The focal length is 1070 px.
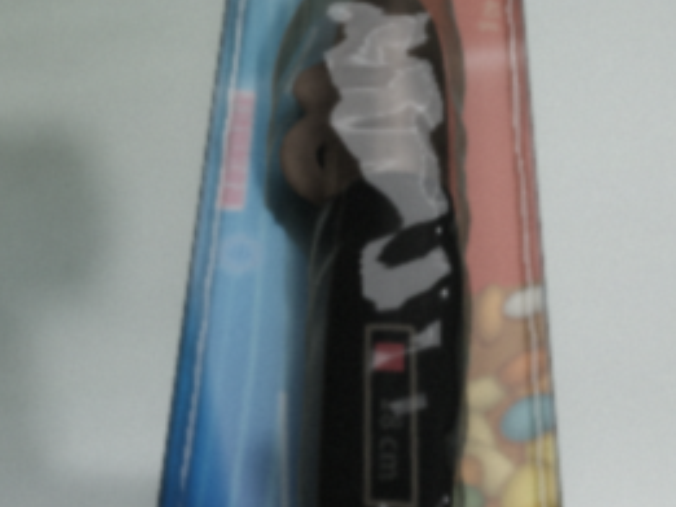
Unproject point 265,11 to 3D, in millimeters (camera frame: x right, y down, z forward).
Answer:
(-18, -60, 263)

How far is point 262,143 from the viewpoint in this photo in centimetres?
24.1

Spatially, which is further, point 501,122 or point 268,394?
point 501,122

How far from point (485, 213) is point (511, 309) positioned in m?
0.02

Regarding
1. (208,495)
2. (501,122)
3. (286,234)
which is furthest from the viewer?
(501,122)

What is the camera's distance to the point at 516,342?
8.58 inches

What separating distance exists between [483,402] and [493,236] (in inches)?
1.55

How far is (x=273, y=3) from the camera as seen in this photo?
0.868 feet

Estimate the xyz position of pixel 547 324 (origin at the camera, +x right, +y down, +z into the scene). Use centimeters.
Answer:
(4.3, 1.5, 22.1)

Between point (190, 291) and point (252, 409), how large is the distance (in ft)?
0.10

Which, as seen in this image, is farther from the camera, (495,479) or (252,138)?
(252,138)

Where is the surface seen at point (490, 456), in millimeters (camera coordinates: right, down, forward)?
(29, 39, 204)

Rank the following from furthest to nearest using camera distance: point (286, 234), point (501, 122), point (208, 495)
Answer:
1. point (501, 122)
2. point (286, 234)
3. point (208, 495)

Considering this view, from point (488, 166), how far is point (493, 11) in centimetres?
4.9

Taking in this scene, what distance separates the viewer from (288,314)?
0.22m

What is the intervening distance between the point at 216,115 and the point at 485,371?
0.09 m

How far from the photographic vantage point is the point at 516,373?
214 millimetres

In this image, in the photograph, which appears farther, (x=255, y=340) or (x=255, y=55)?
(x=255, y=55)

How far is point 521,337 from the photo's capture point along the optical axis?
219 millimetres

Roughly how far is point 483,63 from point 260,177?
64 mm

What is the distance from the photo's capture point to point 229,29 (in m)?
0.26

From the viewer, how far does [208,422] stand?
0.671 ft

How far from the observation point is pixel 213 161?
237 millimetres
